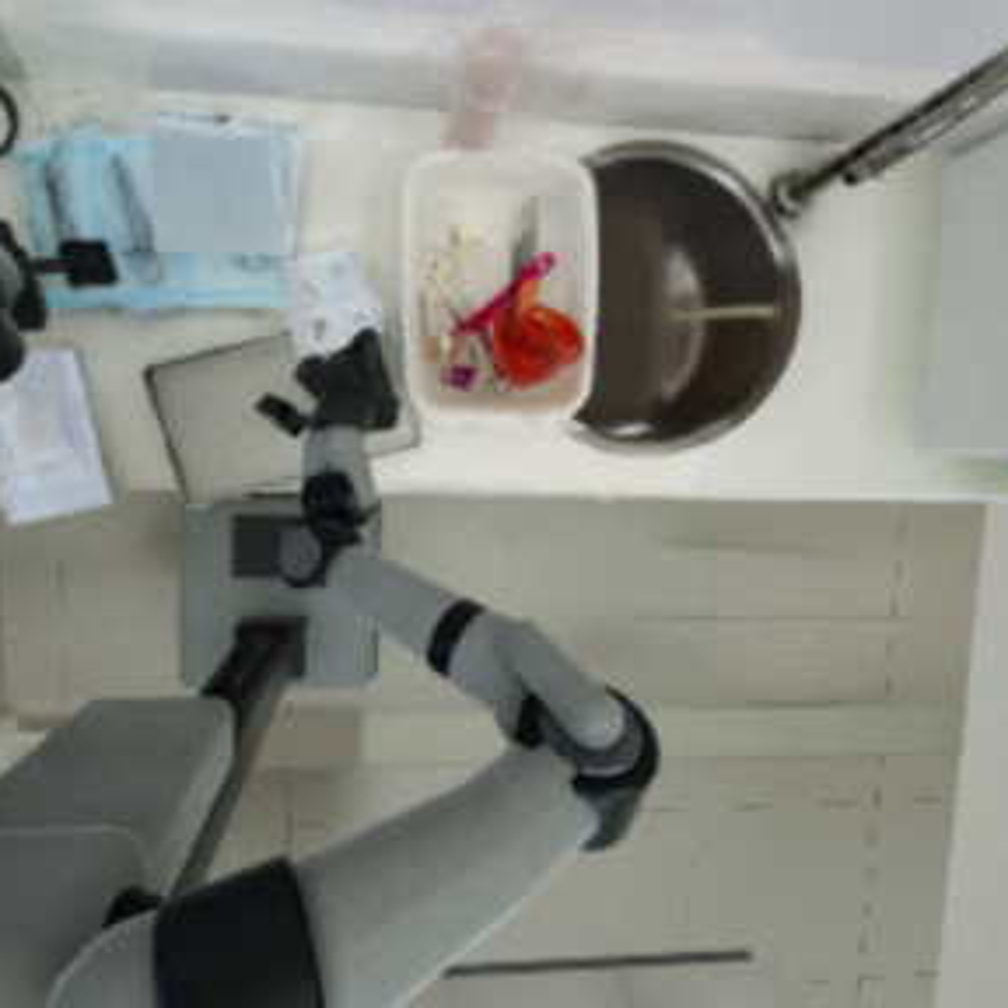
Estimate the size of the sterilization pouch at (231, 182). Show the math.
True size ≈ 16.0 cm
Edges: (150, 177), (296, 186)
Size in pixels = √((296 − 150)² + (186 − 177)²) = 146 px
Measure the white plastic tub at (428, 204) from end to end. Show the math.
True size ≈ 30.0 cm
Edges: (498, 154), (498, 423)
Size in pixels = 423 − 154 = 269 px
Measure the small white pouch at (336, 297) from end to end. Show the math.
True size ≈ 9.9 cm
Edges: (287, 310), (373, 288)
Size in pixels = √((373 − 287)² + (310 − 288)²) = 89 px
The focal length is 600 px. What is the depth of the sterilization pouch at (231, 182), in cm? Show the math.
Distance from the camera = focal length × true size / size in pixels = 600 × 16.0 / 146 = 65.8 cm
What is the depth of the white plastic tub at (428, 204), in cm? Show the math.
Distance from the camera = focal length × true size / size in pixels = 600 × 30.0 / 269 = 66.9 cm
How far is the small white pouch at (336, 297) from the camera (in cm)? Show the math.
Distance from the camera = focal length × true size / size in pixels = 600 × 9.9 / 89 = 66.7 cm
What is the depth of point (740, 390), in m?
0.808
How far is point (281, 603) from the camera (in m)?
1.433
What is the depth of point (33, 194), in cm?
68.0
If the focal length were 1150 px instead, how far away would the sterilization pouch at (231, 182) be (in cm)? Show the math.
Distance from the camera = focal length × true size / size in pixels = 1150 × 16.0 / 146 = 126.0 cm
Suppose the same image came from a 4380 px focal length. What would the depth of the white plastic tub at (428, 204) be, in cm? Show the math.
Distance from the camera = focal length × true size / size in pixels = 4380 × 30.0 / 269 = 488.5 cm
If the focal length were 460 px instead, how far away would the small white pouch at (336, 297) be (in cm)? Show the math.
Distance from the camera = focal length × true size / size in pixels = 460 × 9.9 / 89 = 51.2 cm
